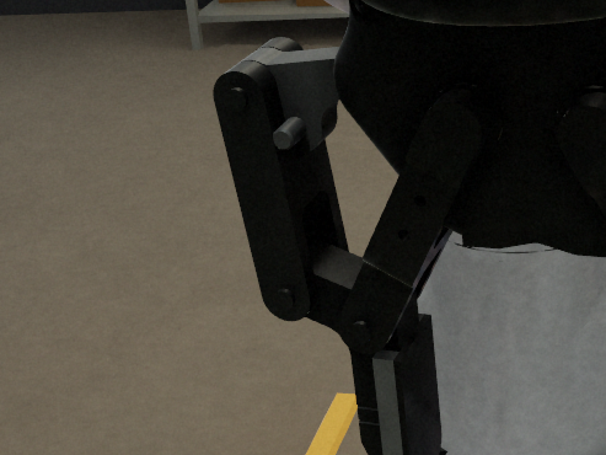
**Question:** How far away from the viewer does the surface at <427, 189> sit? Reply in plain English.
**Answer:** Along the camera's viewing axis, the surface at <427, 189> is 0.258 m out.

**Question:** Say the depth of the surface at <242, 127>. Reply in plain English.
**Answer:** As far as I can tell, the surface at <242, 127> is 0.276 m from the camera.

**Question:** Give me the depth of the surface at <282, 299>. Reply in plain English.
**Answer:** The surface at <282, 299> is at a depth of 0.289 m.

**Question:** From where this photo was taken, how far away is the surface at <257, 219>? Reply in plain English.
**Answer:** The range from the camera to the surface at <257, 219> is 0.284 m.

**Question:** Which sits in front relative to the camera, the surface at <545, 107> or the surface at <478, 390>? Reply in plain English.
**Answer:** In the depth comparison of the surface at <545, 107> and the surface at <478, 390>, the closer one is the surface at <545, 107>.

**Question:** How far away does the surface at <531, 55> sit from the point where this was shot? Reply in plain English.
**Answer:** The range from the camera to the surface at <531, 55> is 0.244 m.

